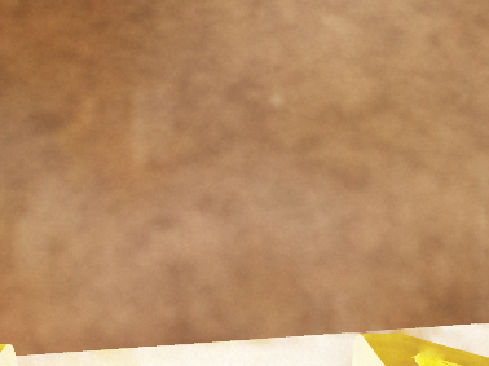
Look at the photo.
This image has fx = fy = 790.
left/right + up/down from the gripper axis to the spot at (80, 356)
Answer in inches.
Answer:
0.6 in left / 0.4 in down.
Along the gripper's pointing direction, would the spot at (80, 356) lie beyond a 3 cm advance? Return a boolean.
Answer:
False
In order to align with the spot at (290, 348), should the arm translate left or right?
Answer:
Right.
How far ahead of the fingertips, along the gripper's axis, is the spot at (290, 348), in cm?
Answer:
1.5 cm.
